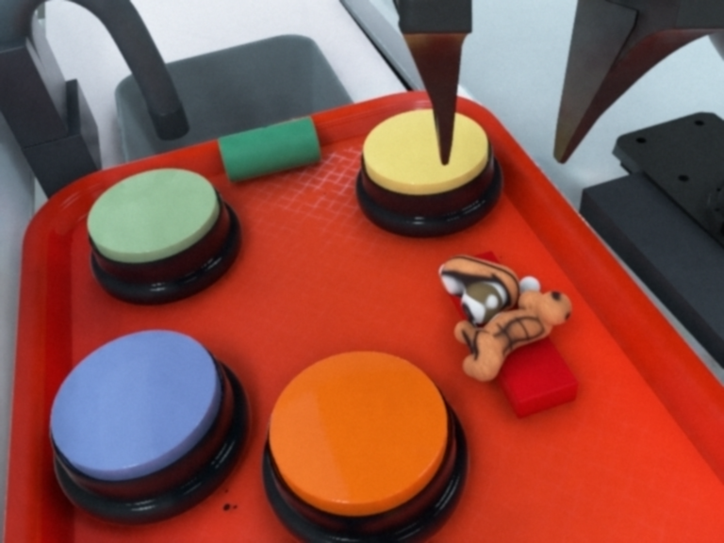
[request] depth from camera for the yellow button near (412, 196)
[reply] Roughly 37.6 centimetres.
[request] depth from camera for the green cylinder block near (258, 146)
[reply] Roughly 42.9 centimetres.
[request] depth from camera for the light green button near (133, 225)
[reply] Roughly 36.8 centimetres.
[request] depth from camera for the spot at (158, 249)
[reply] Roughly 36.0 centimetres.
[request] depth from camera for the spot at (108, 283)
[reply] Roughly 37.7 centimetres.
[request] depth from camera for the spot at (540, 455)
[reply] Roughly 29.3 centimetres.
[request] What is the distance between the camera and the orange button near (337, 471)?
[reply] Roughly 25.7 centimetres.
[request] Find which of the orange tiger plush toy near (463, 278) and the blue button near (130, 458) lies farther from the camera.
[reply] The orange tiger plush toy.
